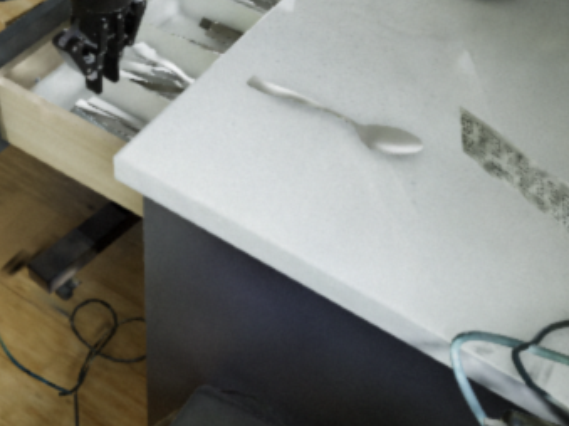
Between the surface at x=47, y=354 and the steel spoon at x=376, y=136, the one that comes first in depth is the steel spoon at x=376, y=136.
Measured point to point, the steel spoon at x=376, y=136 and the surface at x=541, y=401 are 30.3 cm apart.
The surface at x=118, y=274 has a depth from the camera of 168.6 cm.
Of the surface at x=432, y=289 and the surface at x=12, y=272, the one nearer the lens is the surface at x=432, y=289.
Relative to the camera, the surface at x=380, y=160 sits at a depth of 74.7 cm.
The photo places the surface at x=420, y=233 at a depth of 69.1 cm.
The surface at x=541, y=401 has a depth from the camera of 61.2 cm.
